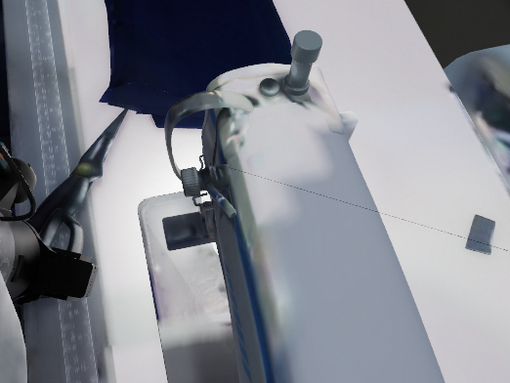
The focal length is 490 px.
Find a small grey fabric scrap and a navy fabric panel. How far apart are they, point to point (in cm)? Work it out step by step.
Small grey fabric scrap: at (482, 232), depth ≈ 54.4 cm
Navy fabric panel: at (157, 109), depth ≈ 54.8 cm
Difference across the image ≈ 38.6 cm
Depth difference = 54.8 − 54.4 = 0.4 cm
Total distance = √(difference across the image² + depth difference²) = √(38.6² + 0.4²) = 38.6 cm
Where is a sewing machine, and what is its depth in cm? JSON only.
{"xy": [270, 352], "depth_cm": 24.9}
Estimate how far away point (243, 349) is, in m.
0.286
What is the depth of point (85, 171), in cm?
50.0
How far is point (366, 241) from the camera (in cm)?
26.8
